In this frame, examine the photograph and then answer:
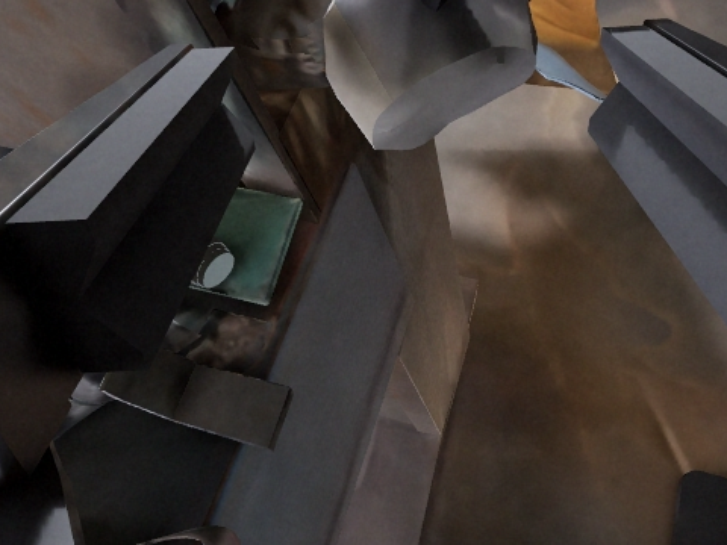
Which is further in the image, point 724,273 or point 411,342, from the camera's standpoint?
point 411,342

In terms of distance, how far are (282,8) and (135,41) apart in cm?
8.2

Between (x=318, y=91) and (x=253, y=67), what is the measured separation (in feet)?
0.20

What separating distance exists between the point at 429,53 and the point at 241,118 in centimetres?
24.2

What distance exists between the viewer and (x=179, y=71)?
0.09m

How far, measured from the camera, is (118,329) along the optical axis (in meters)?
0.06

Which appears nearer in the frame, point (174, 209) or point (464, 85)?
point (174, 209)

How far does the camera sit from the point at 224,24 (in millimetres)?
323

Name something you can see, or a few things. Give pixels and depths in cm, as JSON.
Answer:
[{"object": "grey metal bar", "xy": [180, 383], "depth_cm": 37.4}]

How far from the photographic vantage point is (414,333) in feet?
2.49

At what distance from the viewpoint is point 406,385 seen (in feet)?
2.72

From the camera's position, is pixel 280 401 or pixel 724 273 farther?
pixel 280 401

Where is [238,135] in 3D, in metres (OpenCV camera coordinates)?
(-0.023, -0.025, 0.110)

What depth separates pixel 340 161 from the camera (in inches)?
17.30

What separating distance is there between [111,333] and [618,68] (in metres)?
0.09

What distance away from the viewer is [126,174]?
63 mm

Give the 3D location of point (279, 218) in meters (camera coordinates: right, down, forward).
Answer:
(-0.055, -0.036, 0.394)

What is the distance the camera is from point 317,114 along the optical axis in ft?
1.28
